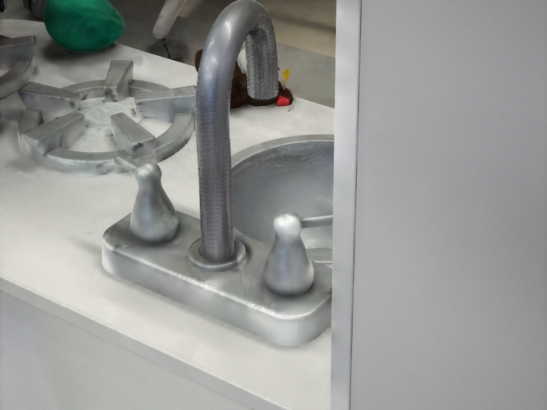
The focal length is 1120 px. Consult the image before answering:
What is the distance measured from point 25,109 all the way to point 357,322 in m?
0.42

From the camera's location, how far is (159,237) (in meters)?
0.68

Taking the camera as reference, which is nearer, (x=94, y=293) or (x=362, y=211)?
(x=362, y=211)

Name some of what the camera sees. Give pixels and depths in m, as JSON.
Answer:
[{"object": "tap knob", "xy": [146, 218], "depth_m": 0.679}, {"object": "tap spout", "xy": [260, 61], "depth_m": 0.678}]

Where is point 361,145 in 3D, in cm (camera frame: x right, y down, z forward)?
(3.8, -2.6, 48.1)

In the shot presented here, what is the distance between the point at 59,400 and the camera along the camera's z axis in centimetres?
73.4

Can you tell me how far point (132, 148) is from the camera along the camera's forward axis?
786 mm

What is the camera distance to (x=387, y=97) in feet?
1.51

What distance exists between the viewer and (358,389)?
555mm

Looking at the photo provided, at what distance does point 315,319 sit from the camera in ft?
2.08

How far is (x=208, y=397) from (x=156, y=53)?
1288mm

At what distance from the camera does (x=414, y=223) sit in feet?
1.58

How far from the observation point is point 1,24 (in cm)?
102.1

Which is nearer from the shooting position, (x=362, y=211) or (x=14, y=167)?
(x=362, y=211)

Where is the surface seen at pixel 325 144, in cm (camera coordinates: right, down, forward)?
(3.8, -4.4, 83.0)

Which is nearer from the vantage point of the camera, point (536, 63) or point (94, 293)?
point (536, 63)

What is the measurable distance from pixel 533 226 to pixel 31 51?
0.58m

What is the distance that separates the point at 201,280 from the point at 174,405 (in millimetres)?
77
